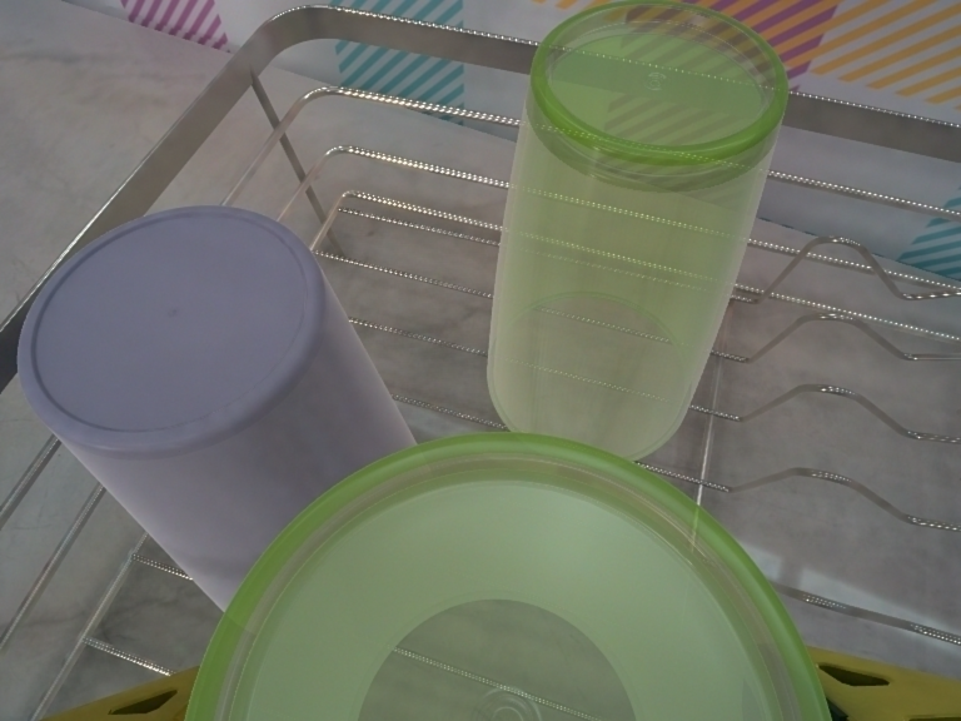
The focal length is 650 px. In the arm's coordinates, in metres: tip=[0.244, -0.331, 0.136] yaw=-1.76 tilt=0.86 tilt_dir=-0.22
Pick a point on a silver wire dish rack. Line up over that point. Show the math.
Silver wire dish rack: at (489, 54)
Where the gripper would land: below the picture
Gap right in the picture ~ 0.010 m
Gap up in the picture ~ 0.229 m
Picture right, in the arm's axes = (cos(yaw), sin(yaw)) = (cos(-1.76), sin(-1.76)) = (-0.188, -0.982)
Picture up, in the arm's axes = (-sin(yaw), cos(yaw)) = (0.982, -0.188)
Move = gap right * picture right + gap up * picture up = 0.010 * (-0.188, -0.982) + 0.229 * (0.982, -0.188) = (0.223, -0.053) m
Target = tip + move = (0.244, -0.331) + (0.223, -0.053) = (0.467, -0.384) m
Length of the move = sqrt(0.223**2 + (-0.053)**2) = 0.229 m
Lined up before moving (within 0.02 m)? 0.229 >= 0.02, so no
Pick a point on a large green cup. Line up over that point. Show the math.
Large green cup: at (636, 178)
Where the gripper would land: below the picture
Gap right in the picture ~ 0.036 m
Gap up in the picture ~ 0.096 m
Picture right, in the arm's axes = (cos(yaw), sin(yaw)) = (cos(-1.76), sin(-1.76)) = (-0.188, -0.982)
Picture up, in the arm's axes = (-sin(yaw), cos(yaw)) = (0.982, -0.188)
Move = gap right * picture right + gap up * picture up = 0.036 * (-0.188, -0.982) + 0.096 * (0.982, -0.188) = (0.088, -0.053) m
Target = tip + move = (0.244, -0.331) + (0.088, -0.053) = (0.332, -0.384) m
Length of the move = sqrt(0.088**2 + (-0.053)**2) = 0.103 m
Lined up before moving (within 0.02 m)? 0.103 >= 0.02, so no
